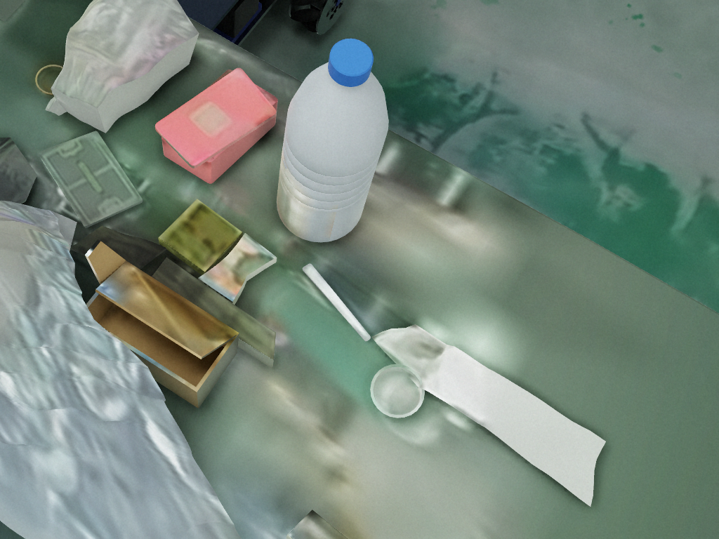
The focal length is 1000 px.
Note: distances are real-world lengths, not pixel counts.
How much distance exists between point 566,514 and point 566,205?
1.035 metres

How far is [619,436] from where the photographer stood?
89.1 centimetres

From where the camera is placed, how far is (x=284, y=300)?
2.945 ft

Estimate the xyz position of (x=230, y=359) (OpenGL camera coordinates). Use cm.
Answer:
(-11.1, -7.8, -86.2)

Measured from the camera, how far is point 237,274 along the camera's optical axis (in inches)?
34.81

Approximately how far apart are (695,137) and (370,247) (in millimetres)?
1187

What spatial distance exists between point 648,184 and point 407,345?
1.109 metres

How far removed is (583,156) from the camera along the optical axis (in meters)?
1.861

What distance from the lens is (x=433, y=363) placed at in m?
0.882

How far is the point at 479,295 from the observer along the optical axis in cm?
92.2

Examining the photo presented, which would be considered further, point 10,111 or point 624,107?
point 624,107

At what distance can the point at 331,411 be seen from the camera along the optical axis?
867 mm

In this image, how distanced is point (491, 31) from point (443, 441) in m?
1.242

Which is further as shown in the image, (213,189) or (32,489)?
(213,189)

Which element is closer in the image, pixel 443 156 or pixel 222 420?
pixel 222 420

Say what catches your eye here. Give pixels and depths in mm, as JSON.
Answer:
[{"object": "translucent rectangular panel", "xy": [86, 194], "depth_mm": 906}, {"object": "flat white strip", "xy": [528, 429], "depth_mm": 873}, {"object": "ribbed bottle", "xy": [321, 142], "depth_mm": 755}, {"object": "small clear dish", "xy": [397, 385], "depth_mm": 880}, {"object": "small brown carton", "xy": [139, 314], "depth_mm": 800}]

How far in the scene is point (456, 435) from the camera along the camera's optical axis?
0.873m

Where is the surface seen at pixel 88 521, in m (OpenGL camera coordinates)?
(-0.188, -0.175, -0.695)
